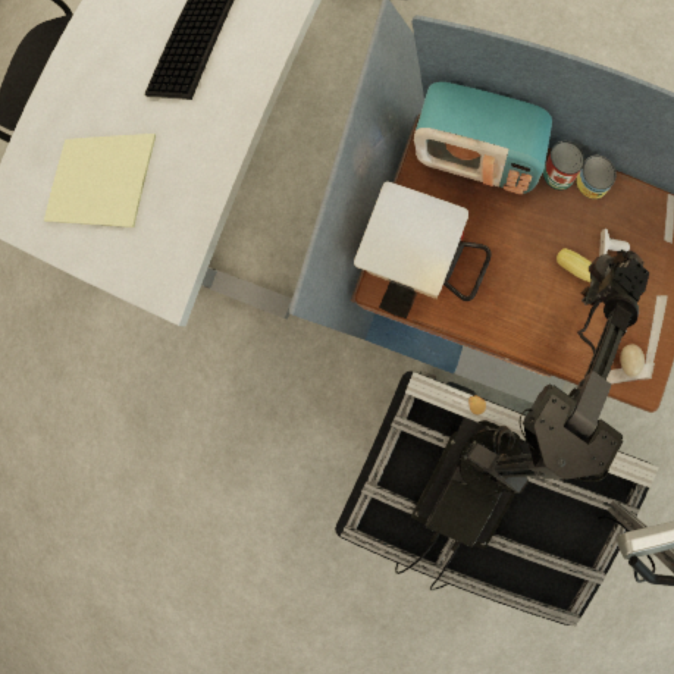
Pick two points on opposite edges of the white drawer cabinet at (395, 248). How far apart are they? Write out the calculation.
Actual size ≈ 14.8 cm
Opposite edges: (362, 236), (449, 269)
Size in pixels = sqrt((449 - 362)^2 + (269 - 236)^2) = 93 px
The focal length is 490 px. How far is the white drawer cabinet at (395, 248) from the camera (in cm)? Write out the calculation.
Distance = focal length * actual size / size in pixels = 490 * 14.8 / 93 = 78.0 cm
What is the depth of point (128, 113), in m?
1.044
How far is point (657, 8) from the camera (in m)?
1.305
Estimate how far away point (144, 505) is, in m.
1.689
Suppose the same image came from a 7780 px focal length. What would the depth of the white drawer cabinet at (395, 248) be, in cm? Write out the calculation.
Distance = focal length * actual size / size in pixels = 7780 * 14.8 / 93 = 1238.1 cm
